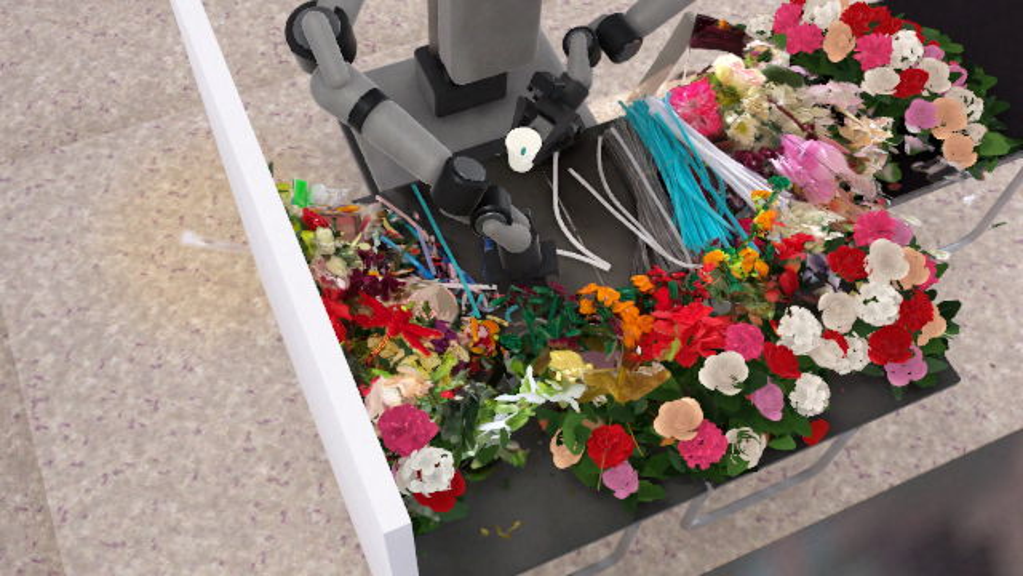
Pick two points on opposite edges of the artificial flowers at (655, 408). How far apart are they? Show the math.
Real size ≈ 42.4 cm
Edges: (550, 444), (846, 344)
Apparent size = √((846 − 550)² + (444 − 344)²) = 312 px
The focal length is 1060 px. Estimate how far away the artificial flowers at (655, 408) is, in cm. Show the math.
Depth = focal length × real size ÷ apparent size = 1060 × 42.4 ÷ 312 = 144.1 cm
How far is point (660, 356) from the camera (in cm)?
136.4
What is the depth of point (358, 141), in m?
2.155
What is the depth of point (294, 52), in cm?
140.6
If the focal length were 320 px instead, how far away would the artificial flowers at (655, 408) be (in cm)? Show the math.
Depth = focal length × real size ÷ apparent size = 320 × 42.4 ÷ 312 = 43.5 cm
